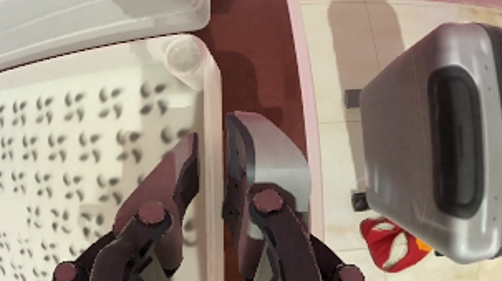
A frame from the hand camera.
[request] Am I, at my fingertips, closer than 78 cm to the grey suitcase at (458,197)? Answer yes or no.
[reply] yes
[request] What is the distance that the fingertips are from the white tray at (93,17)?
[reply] It measures 11.7 cm.
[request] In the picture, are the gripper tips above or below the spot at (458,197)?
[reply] The gripper tips appear above the spot at (458,197) in the picture.
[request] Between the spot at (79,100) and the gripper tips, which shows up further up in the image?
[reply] The spot at (79,100) is further up in the image.
